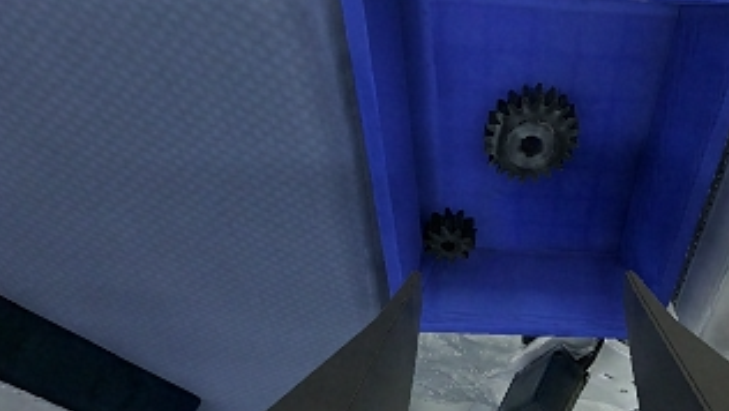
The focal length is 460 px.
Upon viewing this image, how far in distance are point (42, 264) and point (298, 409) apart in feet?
0.837

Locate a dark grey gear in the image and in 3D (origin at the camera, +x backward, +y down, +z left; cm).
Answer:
[510, 151], at (-21.8, -2.7, -7.4)

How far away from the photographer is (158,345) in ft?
1.162

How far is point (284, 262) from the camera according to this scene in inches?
10.87

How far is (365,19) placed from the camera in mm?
167

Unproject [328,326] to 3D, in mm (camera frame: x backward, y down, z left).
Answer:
(-307, 69, 13)

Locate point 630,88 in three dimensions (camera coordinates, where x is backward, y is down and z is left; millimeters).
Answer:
(-195, -57, -129)

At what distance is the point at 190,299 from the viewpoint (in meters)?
0.315

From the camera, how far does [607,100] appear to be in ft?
0.663

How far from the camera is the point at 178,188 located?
10.13 inches

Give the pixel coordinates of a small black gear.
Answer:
(455,243)

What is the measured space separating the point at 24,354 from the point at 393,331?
0.928 ft

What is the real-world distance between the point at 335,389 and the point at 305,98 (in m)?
0.126

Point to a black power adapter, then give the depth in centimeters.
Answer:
[538, 407], 27.8 centimeters

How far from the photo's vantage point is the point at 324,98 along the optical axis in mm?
204

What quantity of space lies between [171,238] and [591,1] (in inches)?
9.41

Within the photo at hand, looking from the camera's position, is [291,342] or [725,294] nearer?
[725,294]

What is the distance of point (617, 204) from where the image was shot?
0.787 feet
